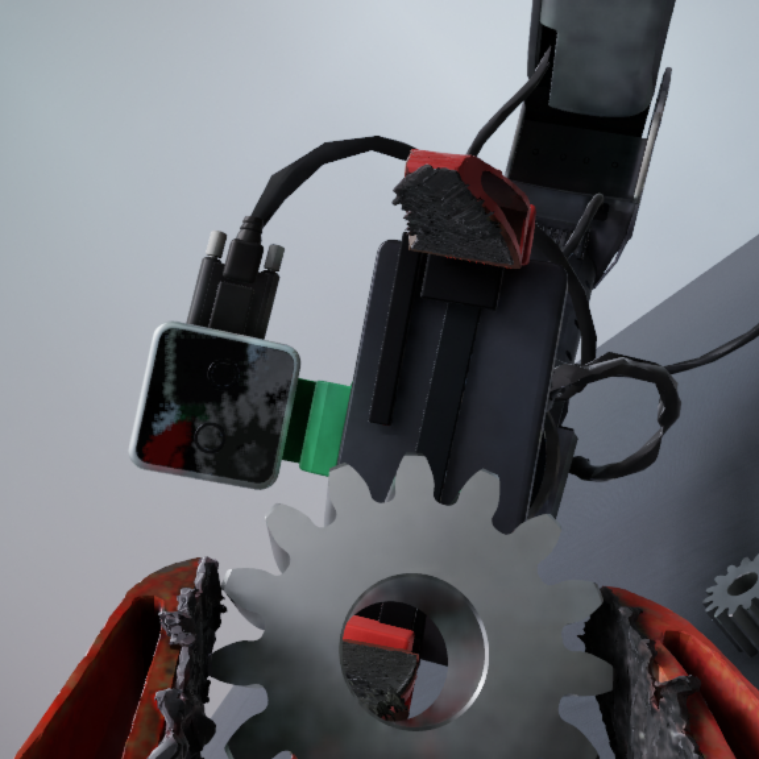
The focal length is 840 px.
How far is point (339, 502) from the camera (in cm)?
9.2
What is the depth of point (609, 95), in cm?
49.6
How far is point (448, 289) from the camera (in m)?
0.22
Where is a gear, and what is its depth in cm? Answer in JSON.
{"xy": [353, 551], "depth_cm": 9.0}
